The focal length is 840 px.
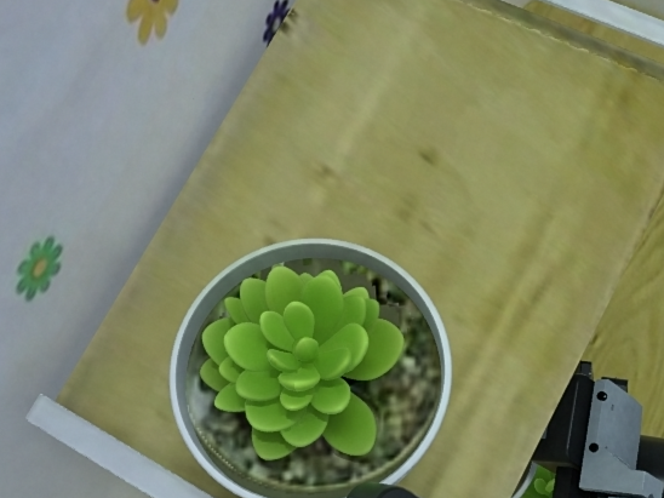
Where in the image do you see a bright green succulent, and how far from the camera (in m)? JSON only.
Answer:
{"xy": [315, 326], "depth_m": 0.268}

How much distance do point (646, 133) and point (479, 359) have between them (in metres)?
0.13

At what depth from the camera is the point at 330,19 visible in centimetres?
44.1

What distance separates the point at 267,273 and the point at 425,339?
0.06m

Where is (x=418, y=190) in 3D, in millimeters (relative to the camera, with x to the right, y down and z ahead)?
(40, -26, 393)

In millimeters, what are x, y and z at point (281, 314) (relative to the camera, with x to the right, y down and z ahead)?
(-16, 21, 270)

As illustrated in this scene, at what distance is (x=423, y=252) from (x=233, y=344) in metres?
0.15

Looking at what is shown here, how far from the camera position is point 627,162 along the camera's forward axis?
1.278ft

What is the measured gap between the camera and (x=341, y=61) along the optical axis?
0.43 metres

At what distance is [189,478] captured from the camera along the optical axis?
347 mm

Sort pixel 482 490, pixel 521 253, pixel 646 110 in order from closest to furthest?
pixel 482 490, pixel 521 253, pixel 646 110

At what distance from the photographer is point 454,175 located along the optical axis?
39.5cm

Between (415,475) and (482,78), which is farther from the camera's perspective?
(482,78)

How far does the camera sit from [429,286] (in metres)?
0.37

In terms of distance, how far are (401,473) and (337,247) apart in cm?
7.9

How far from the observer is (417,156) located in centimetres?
40.1

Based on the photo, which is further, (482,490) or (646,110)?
(646,110)

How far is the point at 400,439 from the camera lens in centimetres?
27.0
